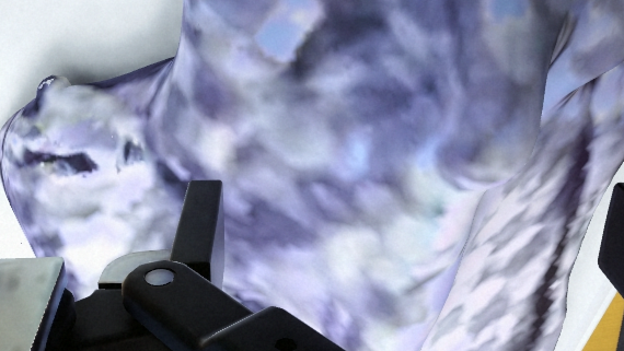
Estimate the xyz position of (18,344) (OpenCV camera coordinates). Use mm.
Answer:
(-38, 22, 91)

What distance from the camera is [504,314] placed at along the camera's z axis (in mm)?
273

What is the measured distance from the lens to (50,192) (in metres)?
0.206

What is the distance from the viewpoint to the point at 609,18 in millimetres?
157

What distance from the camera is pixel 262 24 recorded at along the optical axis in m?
0.158

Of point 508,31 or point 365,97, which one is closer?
point 508,31

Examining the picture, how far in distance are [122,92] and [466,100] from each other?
0.360 ft

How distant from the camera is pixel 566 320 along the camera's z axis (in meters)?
0.304

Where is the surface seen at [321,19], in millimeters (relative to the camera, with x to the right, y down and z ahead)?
(2, -34, 156)

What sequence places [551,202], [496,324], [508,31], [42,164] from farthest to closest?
[496,324]
[551,202]
[42,164]
[508,31]

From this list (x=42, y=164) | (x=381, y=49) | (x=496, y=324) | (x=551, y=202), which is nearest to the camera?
(x=381, y=49)

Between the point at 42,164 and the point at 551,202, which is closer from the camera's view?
the point at 42,164

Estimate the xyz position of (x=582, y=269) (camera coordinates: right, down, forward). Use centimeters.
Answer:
(10.7, 3.7, 28.6)

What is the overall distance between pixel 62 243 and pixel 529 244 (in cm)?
15.3

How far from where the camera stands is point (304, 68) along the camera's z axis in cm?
16.1

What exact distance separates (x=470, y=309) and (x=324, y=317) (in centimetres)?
7.2

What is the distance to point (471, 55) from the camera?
135 millimetres

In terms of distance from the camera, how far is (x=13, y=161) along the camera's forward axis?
0.685 ft

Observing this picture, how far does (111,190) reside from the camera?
8.04 inches

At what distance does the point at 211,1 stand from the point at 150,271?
70 millimetres

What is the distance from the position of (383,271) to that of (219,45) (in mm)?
71

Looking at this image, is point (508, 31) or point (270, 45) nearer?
point (508, 31)

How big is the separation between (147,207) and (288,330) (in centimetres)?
11.9
